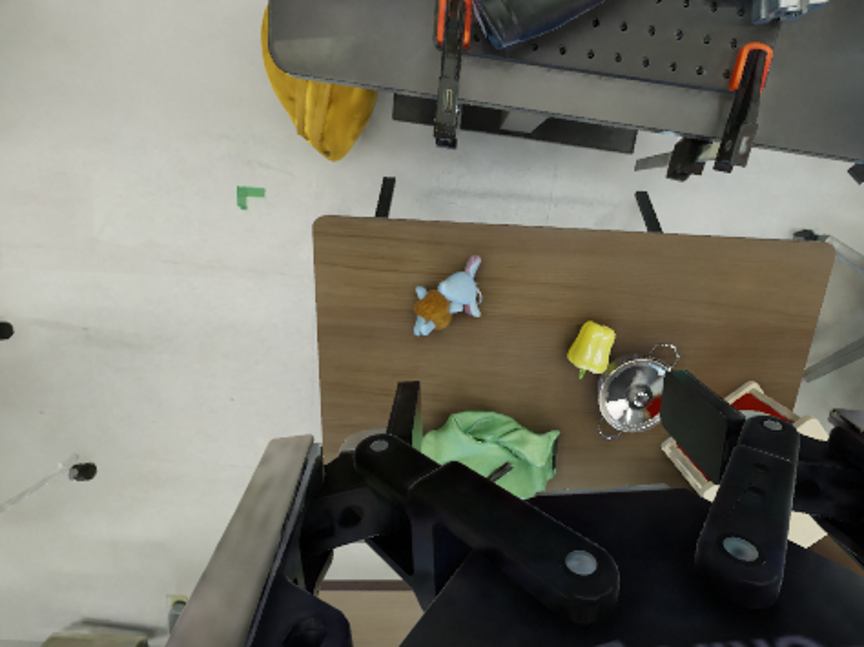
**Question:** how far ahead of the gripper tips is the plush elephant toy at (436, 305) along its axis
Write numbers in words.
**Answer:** three hundred forty-seven millimetres

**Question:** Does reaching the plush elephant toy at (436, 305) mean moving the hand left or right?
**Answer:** left

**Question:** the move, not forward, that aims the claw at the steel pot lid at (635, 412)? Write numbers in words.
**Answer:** right by one hundred ninety-six millimetres and down by two hundred two millimetres

